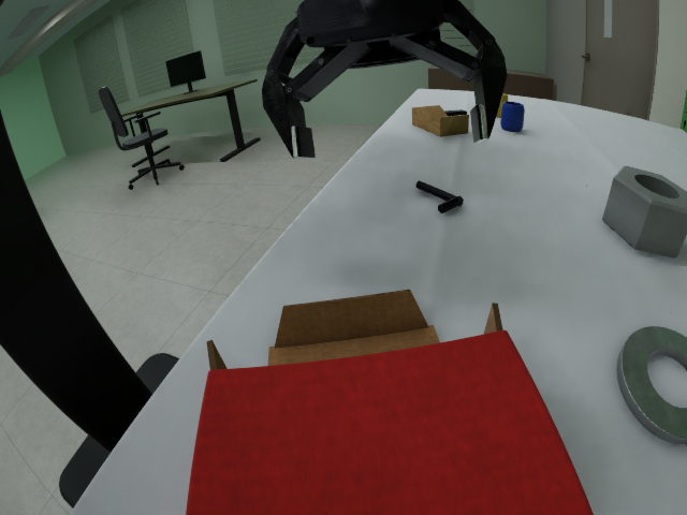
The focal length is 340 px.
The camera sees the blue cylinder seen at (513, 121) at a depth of 497 mm.
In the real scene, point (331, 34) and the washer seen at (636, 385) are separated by 256 mm, point to point.
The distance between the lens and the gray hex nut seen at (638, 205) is 213 mm.
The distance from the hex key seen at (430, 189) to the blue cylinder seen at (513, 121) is 309 mm.
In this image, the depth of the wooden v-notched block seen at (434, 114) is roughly 539 mm.
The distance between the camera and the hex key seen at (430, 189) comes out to 326 mm.
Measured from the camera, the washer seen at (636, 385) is 126 mm away.
